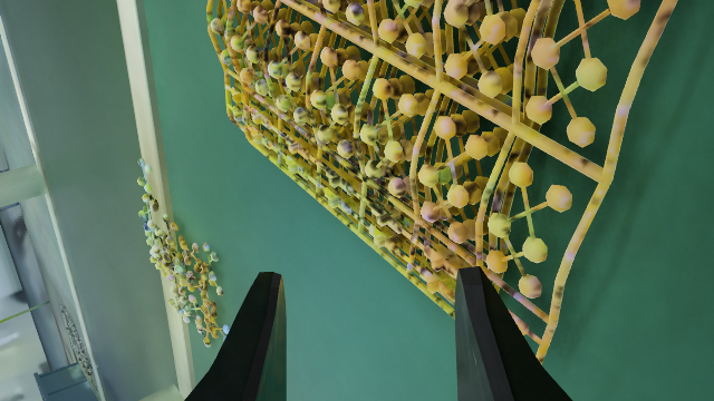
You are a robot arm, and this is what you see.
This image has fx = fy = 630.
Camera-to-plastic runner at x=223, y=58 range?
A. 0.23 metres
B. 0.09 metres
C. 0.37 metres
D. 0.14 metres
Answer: C
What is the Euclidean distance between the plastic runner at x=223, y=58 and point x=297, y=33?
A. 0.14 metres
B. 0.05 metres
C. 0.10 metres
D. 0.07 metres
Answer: C
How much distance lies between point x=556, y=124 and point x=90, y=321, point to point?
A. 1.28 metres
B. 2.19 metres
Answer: A
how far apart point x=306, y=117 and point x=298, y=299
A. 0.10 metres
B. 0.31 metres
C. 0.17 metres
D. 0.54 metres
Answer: C
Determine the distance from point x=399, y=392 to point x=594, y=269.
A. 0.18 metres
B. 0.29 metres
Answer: A
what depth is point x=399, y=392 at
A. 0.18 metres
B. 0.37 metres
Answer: B
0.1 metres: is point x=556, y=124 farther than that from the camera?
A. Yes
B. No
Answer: A
